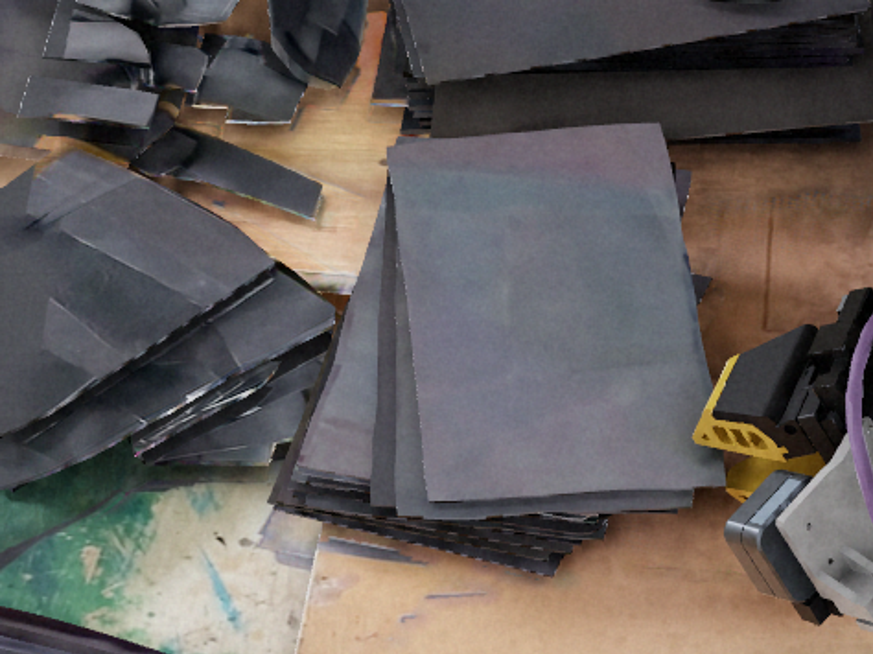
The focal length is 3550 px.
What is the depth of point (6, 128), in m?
1.766
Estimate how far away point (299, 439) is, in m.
1.611
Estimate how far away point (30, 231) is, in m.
1.691
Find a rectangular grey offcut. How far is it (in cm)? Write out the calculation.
Location: (102, 100)
Opposite edges: (24, 96), (156, 108)
Apparent span = √((156 − 24)² + (108 − 96)²) = 133 px
Physical span ≈ 6.7 cm
Depth = focal length × physical span / apparent span = 3550 × 6.7 / 133 = 178.8 cm
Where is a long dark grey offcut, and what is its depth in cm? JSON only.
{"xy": [249, 170], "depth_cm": 176.6}
